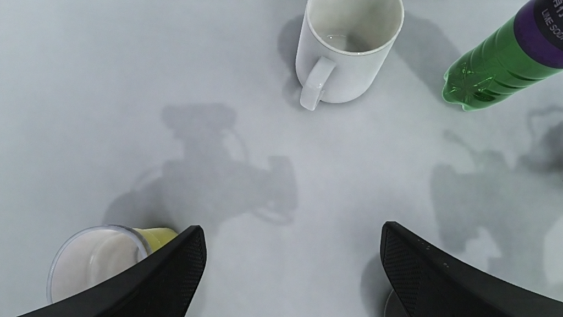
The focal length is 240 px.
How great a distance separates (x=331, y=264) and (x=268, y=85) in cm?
21.6

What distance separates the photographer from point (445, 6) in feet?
0.981

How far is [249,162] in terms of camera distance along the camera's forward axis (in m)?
0.270

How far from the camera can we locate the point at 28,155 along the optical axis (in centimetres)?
27.8

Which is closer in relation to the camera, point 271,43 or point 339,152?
point 339,152

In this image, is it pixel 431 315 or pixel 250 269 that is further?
pixel 250 269

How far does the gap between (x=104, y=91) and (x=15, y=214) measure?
170 mm

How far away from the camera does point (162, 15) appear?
307 millimetres

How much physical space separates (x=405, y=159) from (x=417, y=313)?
0.683 ft

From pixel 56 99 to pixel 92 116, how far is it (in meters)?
0.053

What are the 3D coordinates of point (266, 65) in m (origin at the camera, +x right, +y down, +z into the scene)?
(-0.018, -0.114, 0.291)

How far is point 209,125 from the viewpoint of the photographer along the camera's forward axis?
0.279 meters

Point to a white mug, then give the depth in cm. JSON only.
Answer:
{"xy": [338, 36], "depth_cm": 28.7}

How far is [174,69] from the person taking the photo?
0.961 ft

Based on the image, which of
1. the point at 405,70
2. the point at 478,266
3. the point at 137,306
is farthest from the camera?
the point at 405,70

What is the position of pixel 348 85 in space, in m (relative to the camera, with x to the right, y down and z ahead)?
(0.067, -0.073, 0.235)

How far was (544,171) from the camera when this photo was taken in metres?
0.261

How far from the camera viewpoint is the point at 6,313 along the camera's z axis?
0.248 metres
